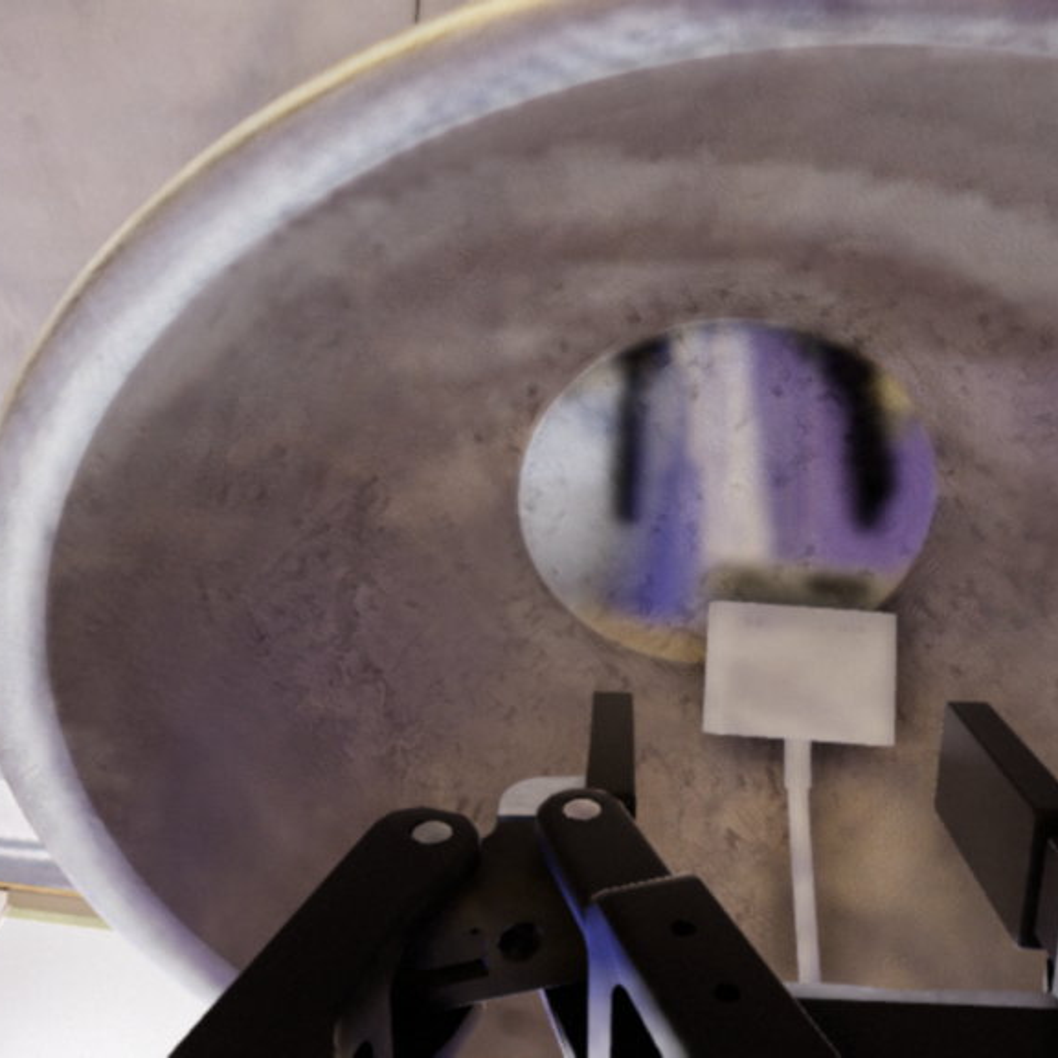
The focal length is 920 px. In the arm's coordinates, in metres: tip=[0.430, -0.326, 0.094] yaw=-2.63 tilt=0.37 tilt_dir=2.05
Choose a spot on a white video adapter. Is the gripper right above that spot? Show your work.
White video adapter: pixel (814, 649)
Spot straight below the gripper: (769, 665)
Gap right in the picture ≈ 0.008 m
Gap up in the picture ≈ 0.002 m
Picture right, in the arm's axes = (cos(yaw), sin(yaw)) = (cos(-2.63), sin(-2.63)) = (-0.872, -0.490)
Picture up, in the arm's axes = (-sin(yaw), cos(yaw)) = (0.490, -0.872)
Move = gap right × picture right + gap up × picture up = 0.008 × (-0.872, -0.490) + 0.002 × (0.490, -0.872) = (-0.006, -0.006) m
New position = tip + move = (0.430, -0.326) + (-0.006, -0.006) = (0.424, -0.332) m
Distance to move = √((-0.006)² + (-0.006)²) = 0.008 m
Lined up (within 0.02 m)? 0.008 < 0.02, so yes
